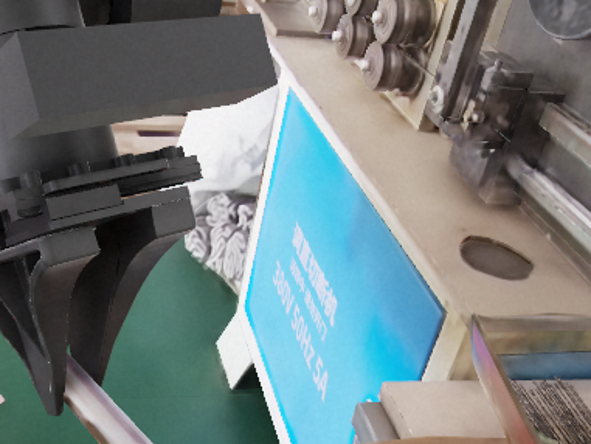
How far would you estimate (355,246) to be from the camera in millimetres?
993

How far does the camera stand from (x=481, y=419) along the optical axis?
2.385ft

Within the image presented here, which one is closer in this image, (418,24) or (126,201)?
(126,201)

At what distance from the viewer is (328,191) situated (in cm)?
109.0

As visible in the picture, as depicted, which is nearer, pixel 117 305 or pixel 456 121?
pixel 117 305

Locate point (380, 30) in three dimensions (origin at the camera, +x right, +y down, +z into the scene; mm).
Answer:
(108, -248, 1031)

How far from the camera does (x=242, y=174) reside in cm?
176.4

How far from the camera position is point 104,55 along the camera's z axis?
224 mm

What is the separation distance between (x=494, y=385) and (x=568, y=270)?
0.265 m

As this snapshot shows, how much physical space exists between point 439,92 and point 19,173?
61.8 cm

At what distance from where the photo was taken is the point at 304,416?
1.152 metres

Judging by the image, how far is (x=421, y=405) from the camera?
0.726 metres

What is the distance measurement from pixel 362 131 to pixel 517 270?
0.310m

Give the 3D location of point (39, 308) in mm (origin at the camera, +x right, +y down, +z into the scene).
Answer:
(-99, 33, 286)

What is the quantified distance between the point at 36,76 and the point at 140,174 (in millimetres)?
83

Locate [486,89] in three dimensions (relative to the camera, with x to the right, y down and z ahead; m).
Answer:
(0.191, -0.135, 0.824)

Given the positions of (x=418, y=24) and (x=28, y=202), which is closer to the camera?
(x=28, y=202)

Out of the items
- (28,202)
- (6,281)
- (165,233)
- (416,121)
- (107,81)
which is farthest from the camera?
(416,121)

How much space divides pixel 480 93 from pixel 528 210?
15.5cm

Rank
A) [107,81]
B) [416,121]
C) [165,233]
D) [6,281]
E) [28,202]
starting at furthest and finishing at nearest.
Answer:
1. [416,121]
2. [6,281]
3. [165,233]
4. [28,202]
5. [107,81]

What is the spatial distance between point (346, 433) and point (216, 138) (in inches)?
35.83

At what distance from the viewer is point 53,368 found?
0.314m

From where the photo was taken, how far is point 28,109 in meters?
0.211
